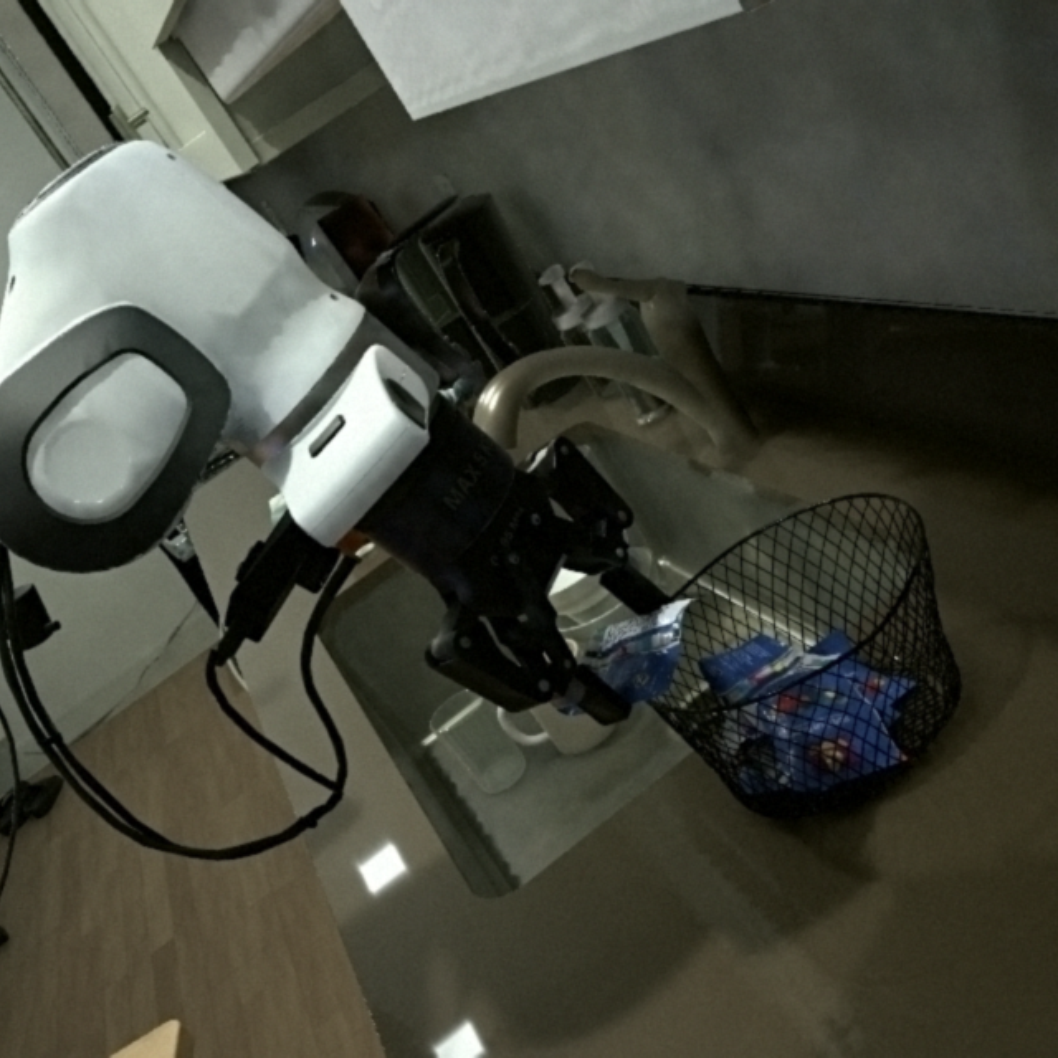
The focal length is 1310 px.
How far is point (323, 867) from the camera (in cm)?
102.1
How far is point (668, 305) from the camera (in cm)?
118.7
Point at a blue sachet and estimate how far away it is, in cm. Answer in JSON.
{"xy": [647, 667], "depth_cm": 64.9}
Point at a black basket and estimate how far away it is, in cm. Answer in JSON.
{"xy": [921, 748], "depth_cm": 75.0}
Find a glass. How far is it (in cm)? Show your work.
Pixel: (468, 744)
Edges: (447, 701), (516, 781)
Span in the image = sqrt((516 - 447)^2 + (781 - 701)^2) = 106 px
True span ≈ 11.5 cm
Distance = focal length * true span / span in the image = 1310 * 11.5 / 106 = 142.1 cm
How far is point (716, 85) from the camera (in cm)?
107.8
